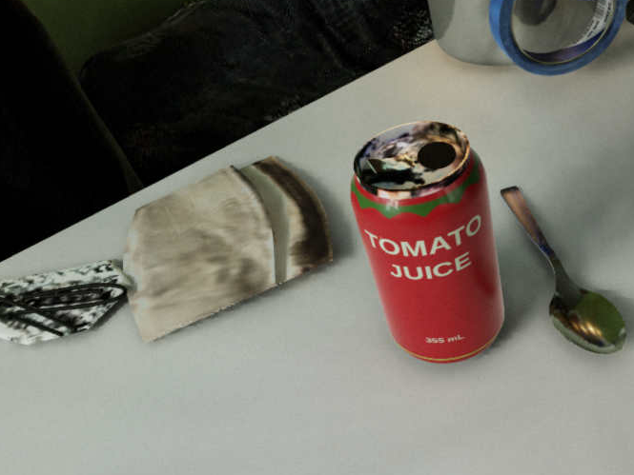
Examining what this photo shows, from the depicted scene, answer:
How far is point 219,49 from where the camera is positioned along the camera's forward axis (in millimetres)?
956

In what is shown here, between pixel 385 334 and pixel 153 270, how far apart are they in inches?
7.47

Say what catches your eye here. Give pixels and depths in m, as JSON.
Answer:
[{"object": "flat beige square", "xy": [260, 203], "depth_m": 0.506}, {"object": "blue tape", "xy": [605, 12], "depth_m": 0.503}, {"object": "red can", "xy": [441, 212], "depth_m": 0.298}, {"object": "speckled packet", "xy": [84, 290], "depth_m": 0.491}]

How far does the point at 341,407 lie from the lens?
0.368m

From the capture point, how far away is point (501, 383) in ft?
1.161

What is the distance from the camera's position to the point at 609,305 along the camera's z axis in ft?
1.193

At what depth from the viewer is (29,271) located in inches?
21.55

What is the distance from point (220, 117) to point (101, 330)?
542 millimetres

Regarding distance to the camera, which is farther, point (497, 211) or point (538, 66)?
point (538, 66)

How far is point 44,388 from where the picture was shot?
44.0cm

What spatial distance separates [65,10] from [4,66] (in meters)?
0.319

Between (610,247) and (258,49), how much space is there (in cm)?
68.4

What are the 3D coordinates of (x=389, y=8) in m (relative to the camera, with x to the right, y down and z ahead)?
(0.116, -0.367, 1.065)

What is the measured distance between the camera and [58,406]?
16.70 inches

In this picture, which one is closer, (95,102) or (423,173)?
(423,173)

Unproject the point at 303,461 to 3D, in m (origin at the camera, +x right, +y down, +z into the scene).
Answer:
(-0.007, 0.117, 0.349)

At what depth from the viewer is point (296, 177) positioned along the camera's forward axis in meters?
0.536

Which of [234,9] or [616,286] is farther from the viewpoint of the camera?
[234,9]
